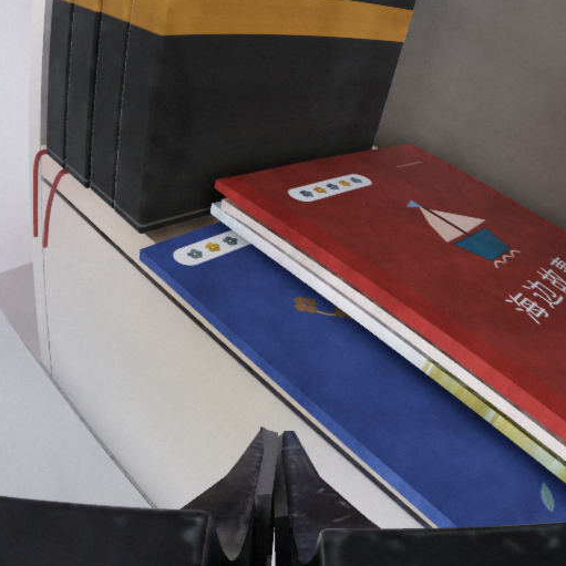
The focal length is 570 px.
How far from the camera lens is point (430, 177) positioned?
308mm

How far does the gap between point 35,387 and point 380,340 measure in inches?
11.83

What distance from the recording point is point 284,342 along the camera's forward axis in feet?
0.65

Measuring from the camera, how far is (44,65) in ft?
0.92

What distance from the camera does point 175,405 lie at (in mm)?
279

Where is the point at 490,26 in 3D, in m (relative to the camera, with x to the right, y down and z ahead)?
(0.128, -0.161, 0.317)

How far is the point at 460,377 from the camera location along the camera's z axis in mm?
185

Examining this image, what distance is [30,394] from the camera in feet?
1.29

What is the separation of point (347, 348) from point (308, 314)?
0.02 m

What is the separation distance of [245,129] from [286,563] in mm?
210

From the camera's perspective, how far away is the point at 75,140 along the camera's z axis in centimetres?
26.5

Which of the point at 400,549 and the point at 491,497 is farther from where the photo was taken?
the point at 491,497

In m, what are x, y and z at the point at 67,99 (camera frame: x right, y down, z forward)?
(-0.106, -0.093, 0.262)

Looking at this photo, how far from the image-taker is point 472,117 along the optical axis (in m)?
0.35

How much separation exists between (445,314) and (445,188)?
4.94 inches
